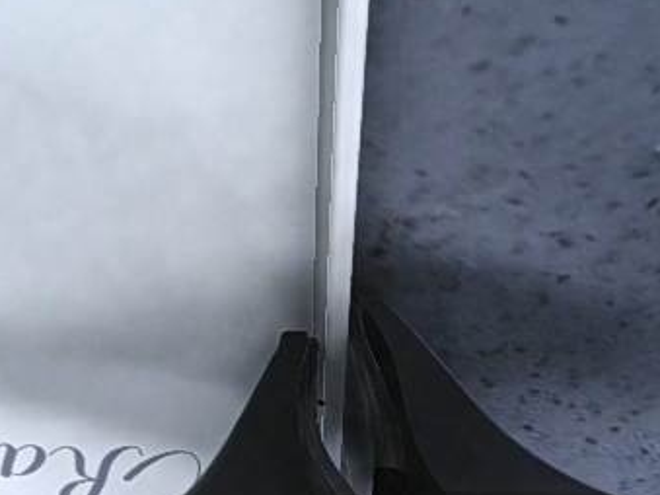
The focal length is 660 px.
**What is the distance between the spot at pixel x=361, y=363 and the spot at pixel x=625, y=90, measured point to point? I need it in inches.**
Around 2.3 in.

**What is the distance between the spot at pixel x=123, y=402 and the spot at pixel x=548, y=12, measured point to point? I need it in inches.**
Around 4.2 in.

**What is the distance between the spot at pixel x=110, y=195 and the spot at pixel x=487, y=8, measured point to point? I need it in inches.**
Around 2.6 in.

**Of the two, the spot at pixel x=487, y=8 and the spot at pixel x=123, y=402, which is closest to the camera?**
The spot at pixel x=487, y=8.

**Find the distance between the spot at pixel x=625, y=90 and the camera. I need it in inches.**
Around 4.1 in.

